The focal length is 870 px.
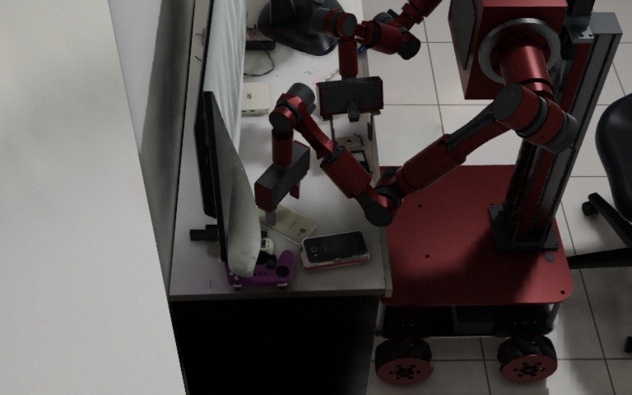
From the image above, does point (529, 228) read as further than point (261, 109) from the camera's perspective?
Yes

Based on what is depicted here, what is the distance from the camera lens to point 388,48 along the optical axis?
2.23 m

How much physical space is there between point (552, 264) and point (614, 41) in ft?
2.57

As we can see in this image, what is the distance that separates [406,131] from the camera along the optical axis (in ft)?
11.20

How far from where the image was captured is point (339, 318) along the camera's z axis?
2.05m

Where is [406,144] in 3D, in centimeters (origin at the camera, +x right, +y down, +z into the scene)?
(35.2, -20.5, 336.6)

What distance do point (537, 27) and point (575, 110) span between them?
474 mm

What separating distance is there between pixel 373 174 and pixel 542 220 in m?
0.69

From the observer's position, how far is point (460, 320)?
2.61 meters

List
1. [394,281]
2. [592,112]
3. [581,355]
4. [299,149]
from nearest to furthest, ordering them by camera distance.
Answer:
1. [299,149]
2. [592,112]
3. [394,281]
4. [581,355]

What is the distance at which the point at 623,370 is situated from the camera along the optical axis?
2750 mm

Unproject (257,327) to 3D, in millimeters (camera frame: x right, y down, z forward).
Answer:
(-140, 309, 2072)

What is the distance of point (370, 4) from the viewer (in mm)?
3922

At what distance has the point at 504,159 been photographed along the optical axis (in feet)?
10.91

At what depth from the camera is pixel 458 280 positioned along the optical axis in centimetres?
256.3

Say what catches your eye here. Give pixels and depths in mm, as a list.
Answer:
- black phone (317,253): 1978 mm
- pale cloth (241,207): 1786 mm
- purple game controller (269,269): 1937 mm

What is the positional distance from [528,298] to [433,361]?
40.6cm

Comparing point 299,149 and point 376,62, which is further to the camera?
point 376,62
